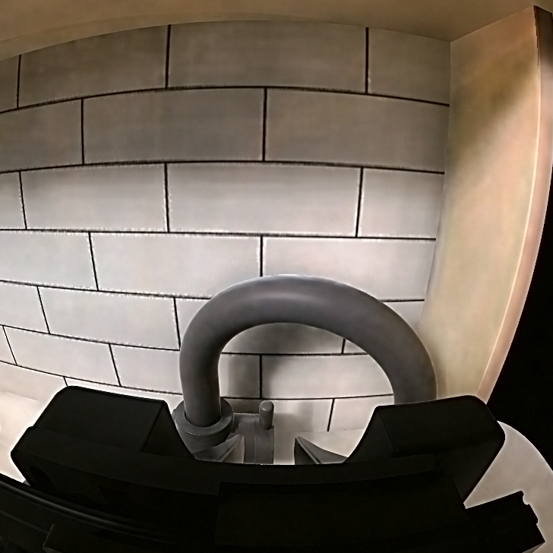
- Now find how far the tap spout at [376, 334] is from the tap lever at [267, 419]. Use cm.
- about 9.1 cm
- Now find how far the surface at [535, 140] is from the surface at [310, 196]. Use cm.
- about 10.7 cm
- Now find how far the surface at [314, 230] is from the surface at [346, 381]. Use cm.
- about 10.3 cm
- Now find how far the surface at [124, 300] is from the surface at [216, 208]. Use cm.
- about 8.0 cm
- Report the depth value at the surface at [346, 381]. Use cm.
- about 21.0 cm
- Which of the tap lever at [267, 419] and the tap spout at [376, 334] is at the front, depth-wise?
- the tap spout
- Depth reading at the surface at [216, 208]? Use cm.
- about 16.6 cm
